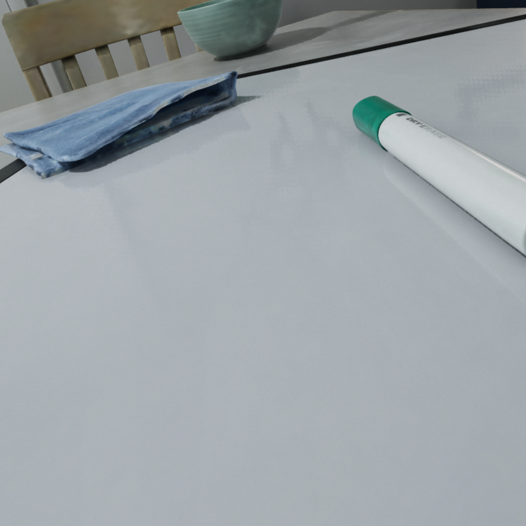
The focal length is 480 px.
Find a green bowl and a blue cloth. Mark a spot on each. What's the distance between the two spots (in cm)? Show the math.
Green bowl: pixel (234, 25), depth ~ 62.5 cm
Blue cloth: pixel (76, 131), depth ~ 35.9 cm
Offset in the image plane ~ 20.9 cm
Depth offset = 62.5 - 35.9 = 26.6 cm
Straight-line distance = sqrt(offset in the image plane**2 + depth offset**2) = sqrt(20.9**2 + 26.6**2) = 33.8 cm
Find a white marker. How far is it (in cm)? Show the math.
Position in the image: (476, 174)
Edges: (486, 225), (517, 170)
Span in pixels = sqrt((517 - 486)**2 + (225 - 170)**2) = 63 px
Physical span ~ 1.9 cm
Depth = focal length * physical span / span in pixels = 480 * 1.9 / 63 = 14.5 cm
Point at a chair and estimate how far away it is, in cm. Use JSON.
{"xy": [151, 8], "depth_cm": 91.5}
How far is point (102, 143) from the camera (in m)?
0.32
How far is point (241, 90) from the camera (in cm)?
42.0
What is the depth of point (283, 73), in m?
0.44
